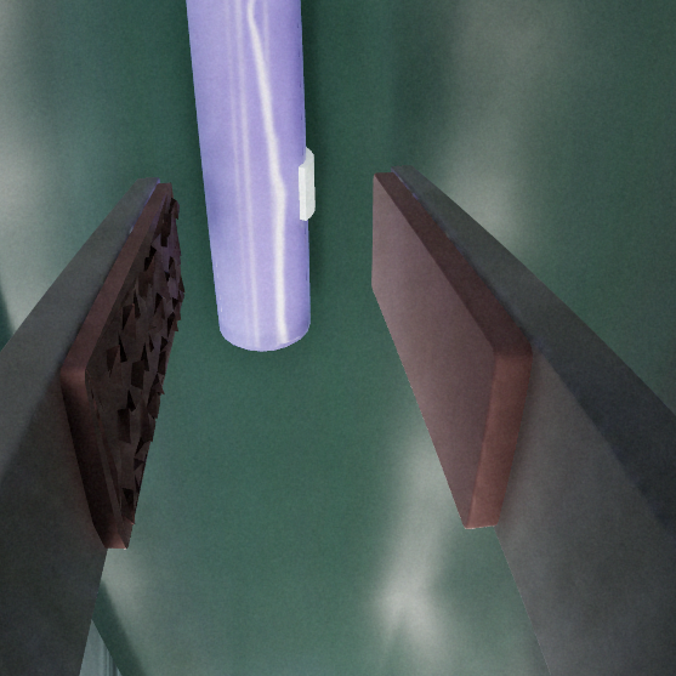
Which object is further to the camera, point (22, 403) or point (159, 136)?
point (159, 136)

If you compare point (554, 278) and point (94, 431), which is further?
point (554, 278)

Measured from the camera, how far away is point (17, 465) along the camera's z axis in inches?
1.35

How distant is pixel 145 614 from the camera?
19.9cm

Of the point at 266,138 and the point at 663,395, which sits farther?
the point at 663,395

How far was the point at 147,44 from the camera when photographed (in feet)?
0.319

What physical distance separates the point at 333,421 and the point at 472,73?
90 millimetres

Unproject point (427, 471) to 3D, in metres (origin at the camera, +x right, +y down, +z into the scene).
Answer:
(0.027, 0.039, 0.183)

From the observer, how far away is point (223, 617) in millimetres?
209

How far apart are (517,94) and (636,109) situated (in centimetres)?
3.4

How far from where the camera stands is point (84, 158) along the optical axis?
0.106 metres

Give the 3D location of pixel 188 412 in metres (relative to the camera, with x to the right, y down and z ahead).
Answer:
(-0.035, 0.018, 0.148)

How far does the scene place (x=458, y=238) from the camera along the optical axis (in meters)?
0.066

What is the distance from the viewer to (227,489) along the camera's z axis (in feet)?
0.549

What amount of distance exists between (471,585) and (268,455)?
0.122 m

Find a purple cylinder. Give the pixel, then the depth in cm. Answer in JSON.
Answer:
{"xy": [263, 62], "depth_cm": 8.7}

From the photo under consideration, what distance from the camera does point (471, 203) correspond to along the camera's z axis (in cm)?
13.3

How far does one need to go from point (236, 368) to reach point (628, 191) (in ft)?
0.340
